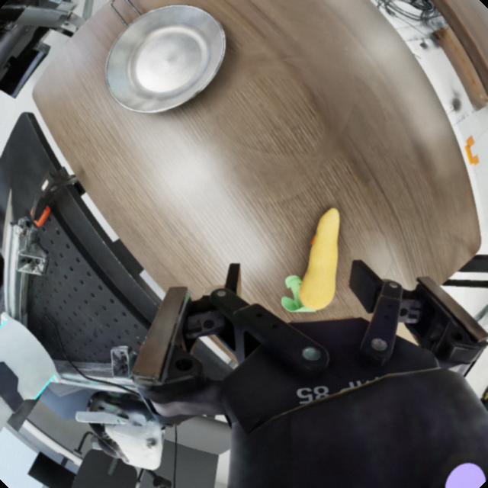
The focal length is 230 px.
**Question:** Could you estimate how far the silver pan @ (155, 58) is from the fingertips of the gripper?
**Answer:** About 10.5 in.

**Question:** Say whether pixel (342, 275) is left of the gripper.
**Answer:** No.

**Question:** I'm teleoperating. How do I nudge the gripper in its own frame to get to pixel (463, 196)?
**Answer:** 10.6 in right, 2.4 in up, 3.5 in forward.

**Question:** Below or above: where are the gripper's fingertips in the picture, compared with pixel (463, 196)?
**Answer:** Below.

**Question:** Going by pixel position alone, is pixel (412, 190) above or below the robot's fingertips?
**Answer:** Above.

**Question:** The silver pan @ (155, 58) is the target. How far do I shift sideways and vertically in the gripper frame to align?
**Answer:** 5.5 in left, 8.1 in up.

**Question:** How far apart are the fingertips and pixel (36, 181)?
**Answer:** About 14.7 in.

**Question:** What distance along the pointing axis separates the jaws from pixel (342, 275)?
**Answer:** About 3.7 in.

